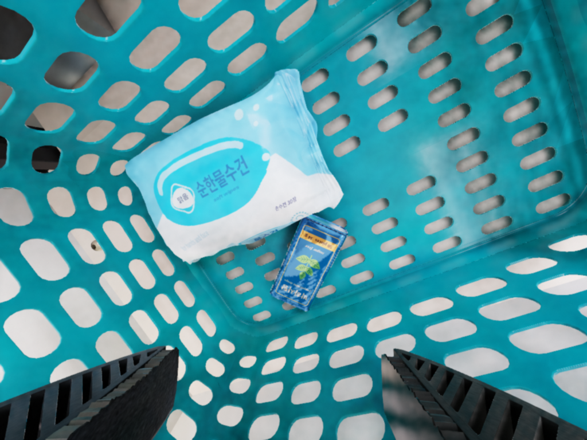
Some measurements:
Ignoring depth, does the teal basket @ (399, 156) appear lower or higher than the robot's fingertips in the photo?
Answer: In the photo, the teal basket @ (399, 156) appears higher than the robot's fingertips.
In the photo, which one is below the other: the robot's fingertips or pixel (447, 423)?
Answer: In the photo, pixel (447, 423) is below the robot's fingertips.
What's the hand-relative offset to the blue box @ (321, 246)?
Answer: Go 2.8 cm right, 4.8 cm up and 6.9 cm forward.
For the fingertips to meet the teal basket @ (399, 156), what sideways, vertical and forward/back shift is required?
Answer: Head 8.8 cm right, 11.7 cm up and 5.6 cm forward.
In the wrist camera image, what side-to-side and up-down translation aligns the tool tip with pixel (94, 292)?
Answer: Move the gripper 12.1 cm left and 1.9 cm up.
